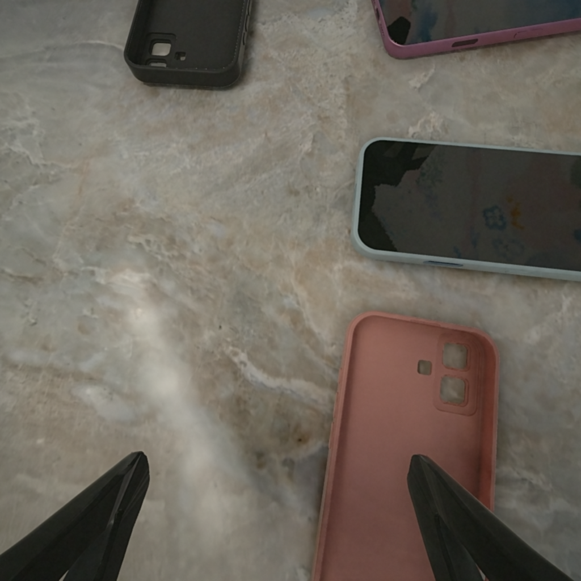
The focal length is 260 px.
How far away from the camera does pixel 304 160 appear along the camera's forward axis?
165 mm

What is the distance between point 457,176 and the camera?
148 mm

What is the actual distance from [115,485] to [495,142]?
0.817ft

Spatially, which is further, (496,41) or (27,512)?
(496,41)

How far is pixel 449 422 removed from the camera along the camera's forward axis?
13.0 centimetres

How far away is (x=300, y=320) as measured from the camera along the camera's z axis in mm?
145

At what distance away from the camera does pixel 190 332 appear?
145 mm

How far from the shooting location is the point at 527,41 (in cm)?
18.1

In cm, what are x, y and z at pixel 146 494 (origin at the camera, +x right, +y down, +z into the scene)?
(-7.1, 10.1, 13.0)

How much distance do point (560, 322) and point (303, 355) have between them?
14.2 centimetres

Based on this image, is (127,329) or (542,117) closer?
(127,329)

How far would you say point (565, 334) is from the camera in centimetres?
14.2

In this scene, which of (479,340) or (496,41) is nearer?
(479,340)

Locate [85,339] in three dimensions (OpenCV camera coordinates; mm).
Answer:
(-114, 27, 145)

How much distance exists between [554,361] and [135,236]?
0.803 feet

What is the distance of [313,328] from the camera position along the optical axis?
144 millimetres

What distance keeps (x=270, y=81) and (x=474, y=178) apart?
0.14m
